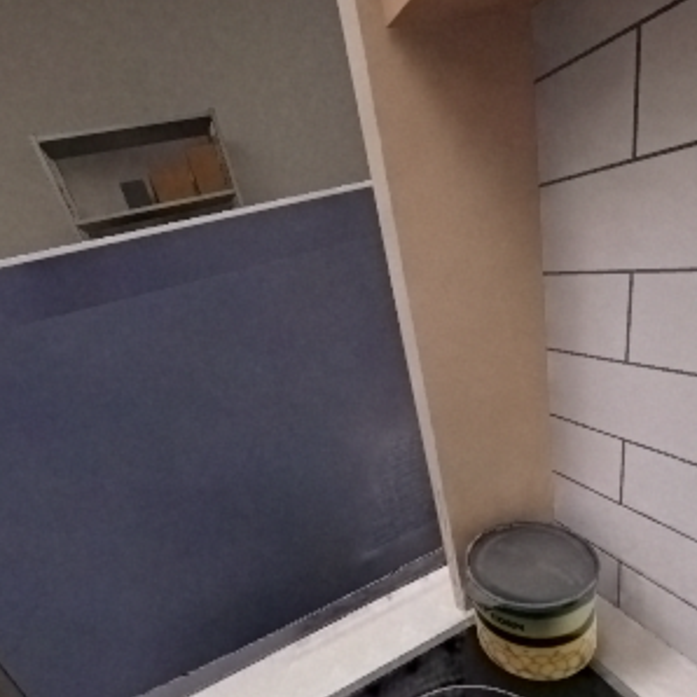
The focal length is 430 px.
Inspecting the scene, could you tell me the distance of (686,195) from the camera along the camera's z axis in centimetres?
15.7

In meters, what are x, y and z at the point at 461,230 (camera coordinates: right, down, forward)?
(0.051, -0.039, 0.207)

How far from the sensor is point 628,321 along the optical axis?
18.2 centimetres

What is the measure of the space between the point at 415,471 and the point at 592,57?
1.146ft

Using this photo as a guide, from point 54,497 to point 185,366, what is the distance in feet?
0.48

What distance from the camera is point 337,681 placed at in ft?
0.67

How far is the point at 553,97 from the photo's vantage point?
203mm

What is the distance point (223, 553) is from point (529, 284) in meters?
0.34

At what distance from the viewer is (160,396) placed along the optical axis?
0.36m

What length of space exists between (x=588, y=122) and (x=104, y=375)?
33.9 centimetres

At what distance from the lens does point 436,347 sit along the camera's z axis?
20.9cm

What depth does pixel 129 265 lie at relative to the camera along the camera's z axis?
355 millimetres

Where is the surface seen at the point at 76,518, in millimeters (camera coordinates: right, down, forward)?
(-221, 153, 334)

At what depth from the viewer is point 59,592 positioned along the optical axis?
0.33 m
